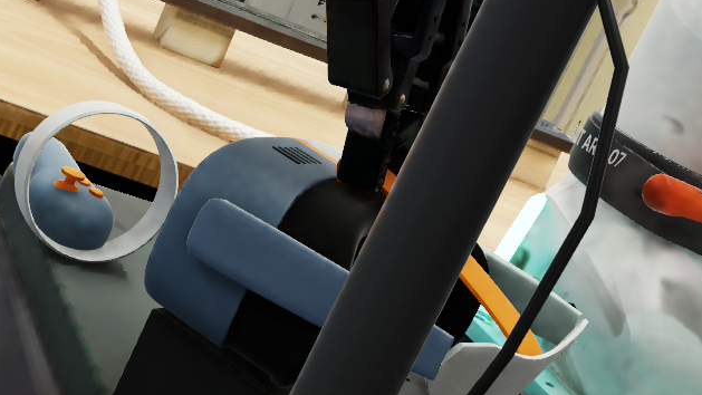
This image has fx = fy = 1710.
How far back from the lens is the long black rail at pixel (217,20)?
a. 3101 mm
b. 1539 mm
b
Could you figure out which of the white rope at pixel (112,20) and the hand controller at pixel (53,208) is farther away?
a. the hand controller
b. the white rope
b
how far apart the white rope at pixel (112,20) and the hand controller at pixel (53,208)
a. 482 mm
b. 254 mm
a
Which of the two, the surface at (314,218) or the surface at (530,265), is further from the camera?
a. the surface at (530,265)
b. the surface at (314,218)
a
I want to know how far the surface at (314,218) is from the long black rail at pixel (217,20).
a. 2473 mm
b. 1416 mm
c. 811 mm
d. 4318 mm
c
